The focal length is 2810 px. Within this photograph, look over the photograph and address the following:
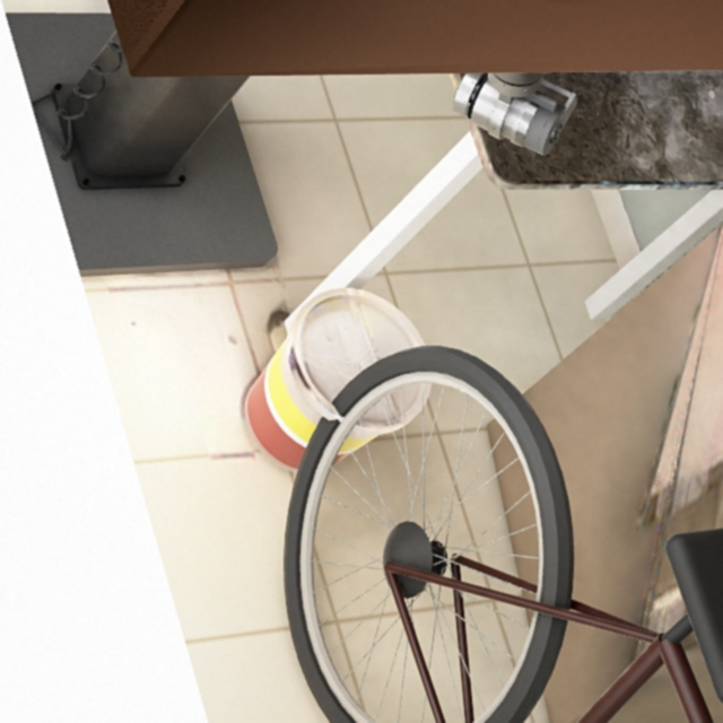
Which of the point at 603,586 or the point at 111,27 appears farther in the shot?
the point at 111,27

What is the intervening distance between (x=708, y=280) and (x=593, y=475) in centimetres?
41.9

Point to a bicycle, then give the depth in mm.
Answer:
[495,392], 4066 mm

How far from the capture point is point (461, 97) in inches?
150.32

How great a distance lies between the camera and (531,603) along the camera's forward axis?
396.5 cm

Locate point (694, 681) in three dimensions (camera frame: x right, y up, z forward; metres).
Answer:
(0.446, -0.429, 3.765)

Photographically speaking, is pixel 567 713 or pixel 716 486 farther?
pixel 567 713

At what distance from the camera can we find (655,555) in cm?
434.3

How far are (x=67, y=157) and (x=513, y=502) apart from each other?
36.90 inches

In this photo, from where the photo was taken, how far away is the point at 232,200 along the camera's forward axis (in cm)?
471.5

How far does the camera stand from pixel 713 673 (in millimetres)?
3658

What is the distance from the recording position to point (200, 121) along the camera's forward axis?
4.512 meters

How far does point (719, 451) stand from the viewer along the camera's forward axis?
4216 millimetres

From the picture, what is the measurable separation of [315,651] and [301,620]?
0.057 meters

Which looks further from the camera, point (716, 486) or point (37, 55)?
point (37, 55)

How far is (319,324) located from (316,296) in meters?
0.046

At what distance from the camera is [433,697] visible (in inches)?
162.04

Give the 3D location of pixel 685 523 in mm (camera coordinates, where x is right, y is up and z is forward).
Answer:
(493, -247, 4281)
